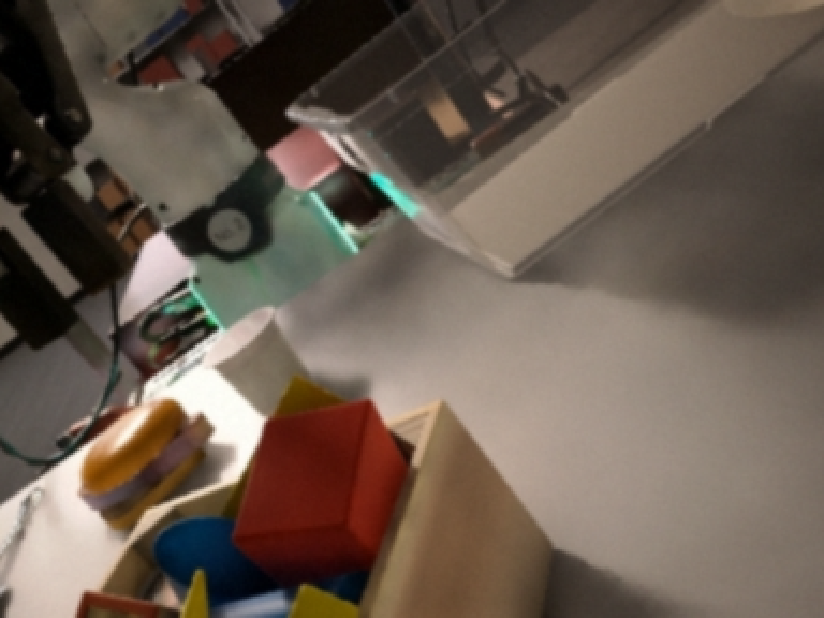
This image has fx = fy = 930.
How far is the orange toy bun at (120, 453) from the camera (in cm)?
51.3
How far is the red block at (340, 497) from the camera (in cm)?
24.2
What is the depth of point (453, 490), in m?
0.25
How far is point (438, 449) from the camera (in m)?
0.25
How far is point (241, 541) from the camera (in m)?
0.23
